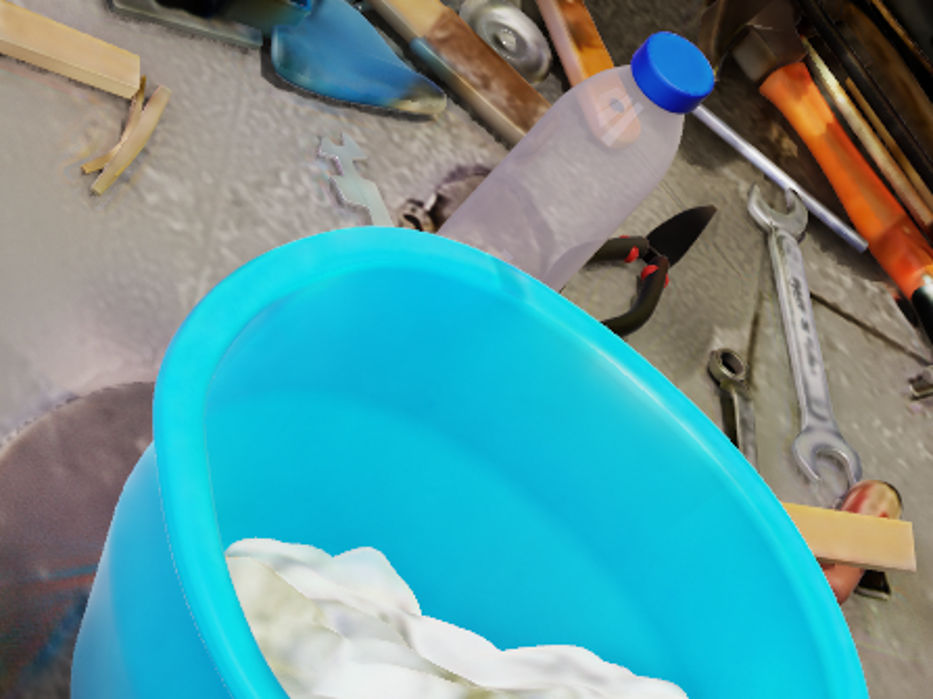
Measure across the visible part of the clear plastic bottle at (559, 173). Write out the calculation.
Actual size: about 6.3 cm
Edge pixels: (521, 139), (617, 227)
Apparent size = sqrt((617 - 521)^2 + (227 - 139)^2) = 130 px
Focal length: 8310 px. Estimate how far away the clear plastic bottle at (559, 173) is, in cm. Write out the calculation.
Depth = focal length * actual size / apparent size = 8310 * 6.3 / 130 = 402.7 cm
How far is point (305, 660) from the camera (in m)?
3.697
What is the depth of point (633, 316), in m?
4.124
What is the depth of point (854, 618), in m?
4.102
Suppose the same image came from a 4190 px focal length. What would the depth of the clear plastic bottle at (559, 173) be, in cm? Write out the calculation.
Depth = focal length * actual size / apparent size = 4190 * 6.3 / 130 = 203.1 cm
